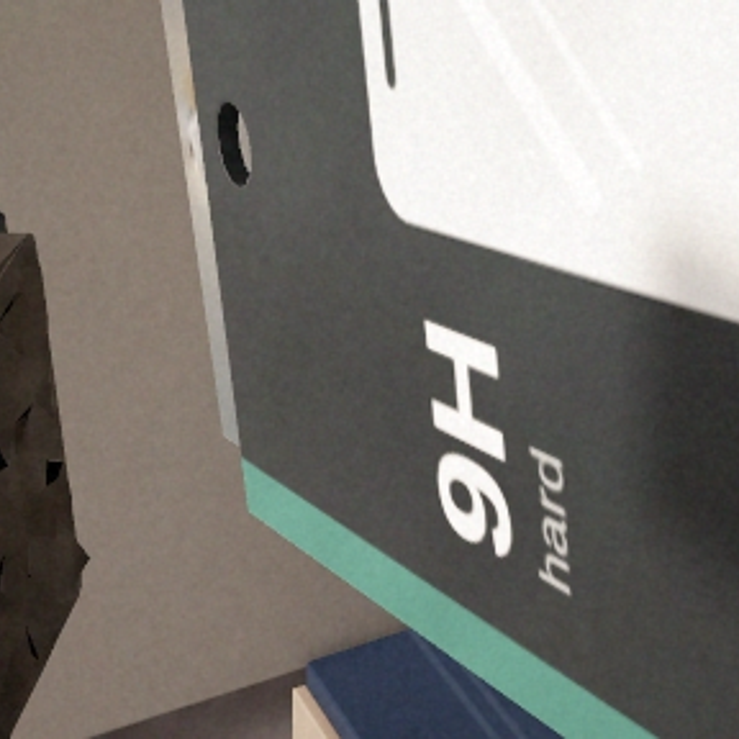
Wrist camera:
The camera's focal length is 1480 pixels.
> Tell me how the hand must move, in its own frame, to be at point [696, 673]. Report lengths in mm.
Right by 18 millimeters, down by 34 millimeters and forward by 21 millimeters.
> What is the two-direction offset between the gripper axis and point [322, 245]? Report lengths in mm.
Left by 19 millimeters and down by 15 millimeters.
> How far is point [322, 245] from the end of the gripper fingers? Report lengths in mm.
Roughly 79 millimeters.
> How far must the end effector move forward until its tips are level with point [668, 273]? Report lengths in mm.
Roughly 26 millimeters.
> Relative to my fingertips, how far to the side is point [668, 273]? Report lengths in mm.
Right by 15 millimeters.
